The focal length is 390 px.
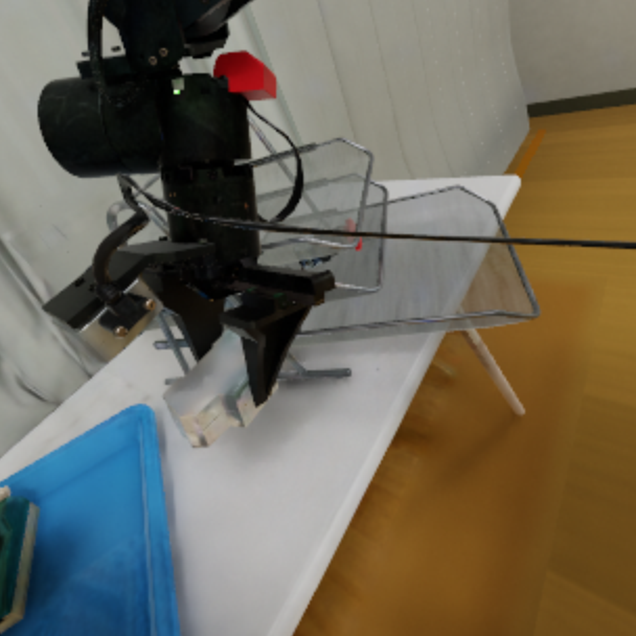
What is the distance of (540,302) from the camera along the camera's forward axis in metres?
1.383

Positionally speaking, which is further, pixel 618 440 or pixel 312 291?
pixel 618 440

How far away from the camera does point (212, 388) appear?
26.3 cm

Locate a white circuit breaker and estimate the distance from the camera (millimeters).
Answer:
(210, 398), 257 millimeters

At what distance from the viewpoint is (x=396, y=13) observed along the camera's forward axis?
1061mm

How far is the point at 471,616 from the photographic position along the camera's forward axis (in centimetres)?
89.1

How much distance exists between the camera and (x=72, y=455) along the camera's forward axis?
0.466m

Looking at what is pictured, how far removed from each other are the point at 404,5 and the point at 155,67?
4.290 ft

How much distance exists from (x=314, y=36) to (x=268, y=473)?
3.028 feet

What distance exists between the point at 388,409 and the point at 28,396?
0.500m

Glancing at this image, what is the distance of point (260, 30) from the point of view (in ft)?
2.305

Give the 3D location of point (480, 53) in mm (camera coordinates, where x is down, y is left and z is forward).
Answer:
(-1218, -698, 1613)

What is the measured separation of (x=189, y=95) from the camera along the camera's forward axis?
188mm

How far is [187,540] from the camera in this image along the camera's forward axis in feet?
1.232

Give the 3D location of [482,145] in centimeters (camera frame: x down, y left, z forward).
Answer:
(-81.1, -70.2, 167.4)

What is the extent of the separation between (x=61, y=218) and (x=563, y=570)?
111.8cm
